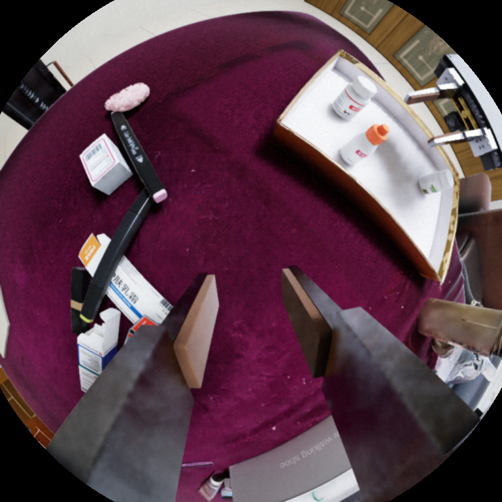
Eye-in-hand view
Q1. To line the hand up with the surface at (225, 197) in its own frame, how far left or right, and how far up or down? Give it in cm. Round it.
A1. 2 centimetres to the left; 4 centimetres up.

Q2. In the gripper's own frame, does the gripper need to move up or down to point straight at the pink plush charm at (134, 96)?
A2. Up.

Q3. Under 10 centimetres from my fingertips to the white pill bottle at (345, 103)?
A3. No.

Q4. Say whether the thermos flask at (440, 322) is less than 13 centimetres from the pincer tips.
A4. No.

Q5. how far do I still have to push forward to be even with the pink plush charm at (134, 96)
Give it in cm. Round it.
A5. Approx. 11 centimetres.

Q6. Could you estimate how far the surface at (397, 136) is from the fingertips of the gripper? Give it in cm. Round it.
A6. Approx. 35 centimetres.

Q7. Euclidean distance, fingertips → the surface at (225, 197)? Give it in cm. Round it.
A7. Approx. 12 centimetres.

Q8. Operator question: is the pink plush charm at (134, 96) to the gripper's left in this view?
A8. Yes.

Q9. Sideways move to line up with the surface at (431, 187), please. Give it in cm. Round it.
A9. 29 centimetres to the right.

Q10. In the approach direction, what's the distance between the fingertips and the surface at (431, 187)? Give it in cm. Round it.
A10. Approx. 14 centimetres.

